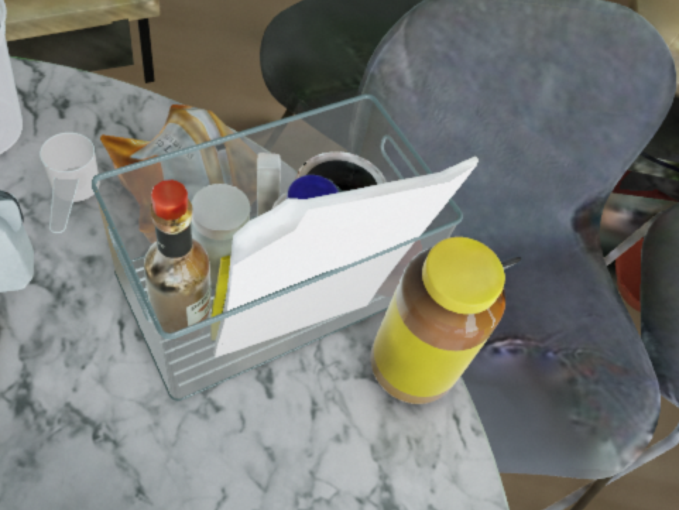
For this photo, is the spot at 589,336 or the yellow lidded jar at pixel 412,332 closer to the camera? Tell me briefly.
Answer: It looks like the yellow lidded jar at pixel 412,332 is nearer.
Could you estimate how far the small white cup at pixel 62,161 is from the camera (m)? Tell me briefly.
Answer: Approximately 0.670 metres.
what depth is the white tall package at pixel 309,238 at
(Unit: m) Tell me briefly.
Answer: I'd estimate 0.440 metres.
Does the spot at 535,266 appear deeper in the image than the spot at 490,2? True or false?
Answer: True.
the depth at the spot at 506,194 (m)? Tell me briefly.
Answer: About 1.068 metres from the camera.
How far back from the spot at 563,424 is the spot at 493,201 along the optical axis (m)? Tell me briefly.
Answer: I'd say 0.159 metres.
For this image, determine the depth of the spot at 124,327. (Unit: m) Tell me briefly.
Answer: 0.602 metres, roughly.
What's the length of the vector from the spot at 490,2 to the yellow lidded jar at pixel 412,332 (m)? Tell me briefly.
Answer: Around 0.503 metres, point to point.
